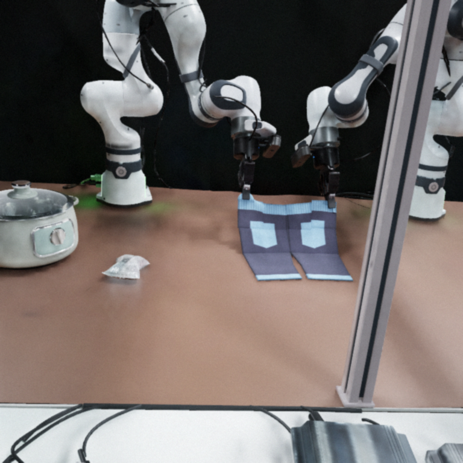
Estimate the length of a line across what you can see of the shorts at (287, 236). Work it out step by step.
Physical size: about 28.2 cm
Endpoints: (239, 236), (337, 236)
Size in the image = 337 - 239 = 98 px
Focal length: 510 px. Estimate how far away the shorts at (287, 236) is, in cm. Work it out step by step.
Depth = focal length * physical size / size in the image = 510 * 28.2 / 98 = 146.8 cm
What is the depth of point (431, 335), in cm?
107.9
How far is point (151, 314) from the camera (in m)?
1.082
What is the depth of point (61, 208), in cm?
124.7
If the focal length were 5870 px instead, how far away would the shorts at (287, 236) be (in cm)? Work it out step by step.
Depth = focal length * physical size / size in the image = 5870 * 28.2 / 98 = 1689.1 cm
